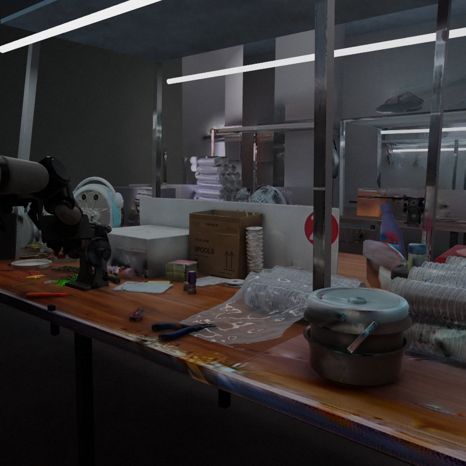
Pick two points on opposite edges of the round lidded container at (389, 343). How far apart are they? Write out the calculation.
Actual size: about 13.5 cm
Edge pixels: (308, 343), (404, 351)
Apparent size = sqrt((404 - 308)^2 + (351 - 343)^2) = 96 px
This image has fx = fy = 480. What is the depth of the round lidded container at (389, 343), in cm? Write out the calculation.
Distance from the camera = focal length * actual size / apparent size = 480 * 13.5 / 96 = 67.5 cm
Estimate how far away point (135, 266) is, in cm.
138.7
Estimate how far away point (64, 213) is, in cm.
92.7
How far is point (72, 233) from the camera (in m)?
1.01
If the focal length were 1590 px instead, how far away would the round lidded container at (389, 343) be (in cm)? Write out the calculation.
Distance from the camera = focal length * actual size / apparent size = 1590 * 13.5 / 96 = 223.6 cm
